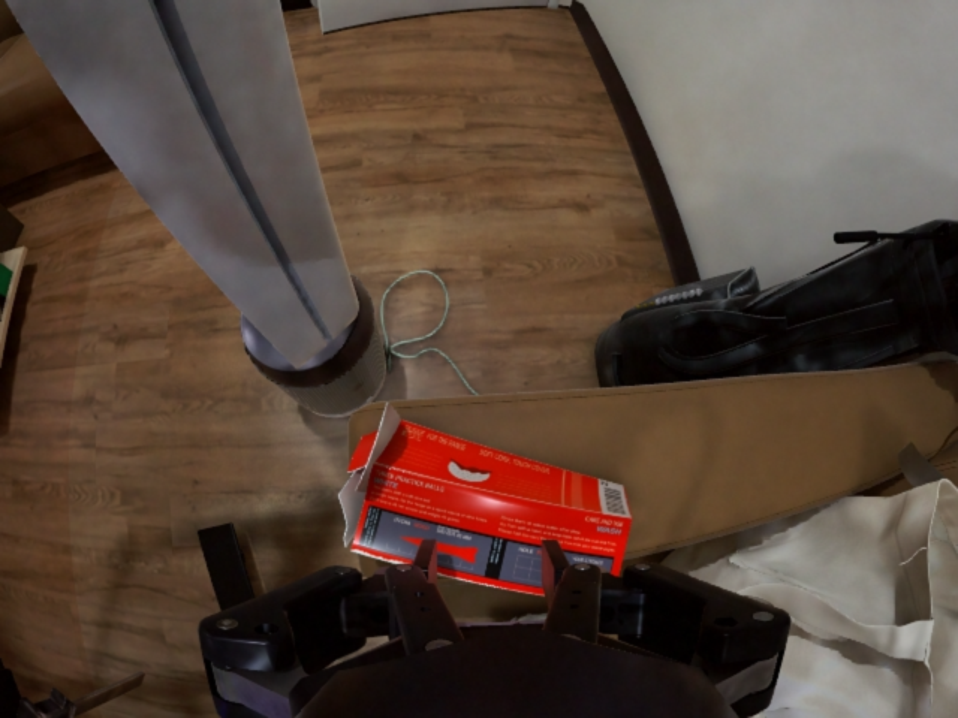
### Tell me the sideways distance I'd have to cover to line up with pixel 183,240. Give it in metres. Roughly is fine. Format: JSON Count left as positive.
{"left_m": 0.19}

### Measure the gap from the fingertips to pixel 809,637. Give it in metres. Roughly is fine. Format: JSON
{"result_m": 0.30}

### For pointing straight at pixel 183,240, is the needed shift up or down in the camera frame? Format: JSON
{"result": "up"}

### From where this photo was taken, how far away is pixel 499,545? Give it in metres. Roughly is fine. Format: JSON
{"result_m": 0.20}

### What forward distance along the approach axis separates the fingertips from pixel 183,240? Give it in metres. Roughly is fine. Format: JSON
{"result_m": 0.05}

